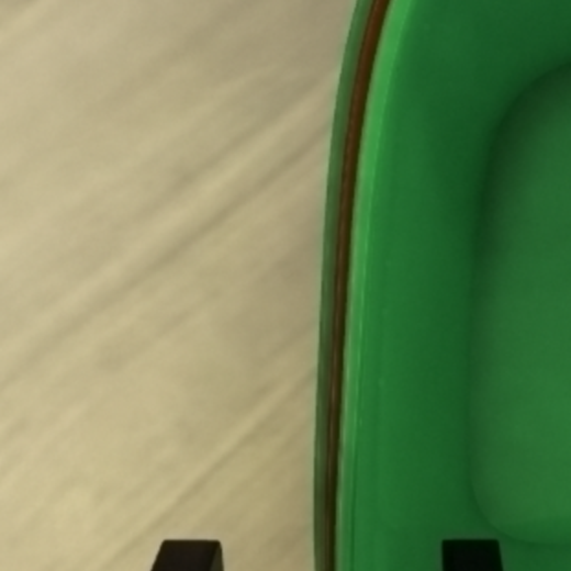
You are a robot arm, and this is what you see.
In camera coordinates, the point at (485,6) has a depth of 156 millimeters.
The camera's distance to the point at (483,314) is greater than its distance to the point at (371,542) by 55 millimeters.
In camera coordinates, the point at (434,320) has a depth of 180 millimeters.
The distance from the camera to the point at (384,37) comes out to 104 millimeters.
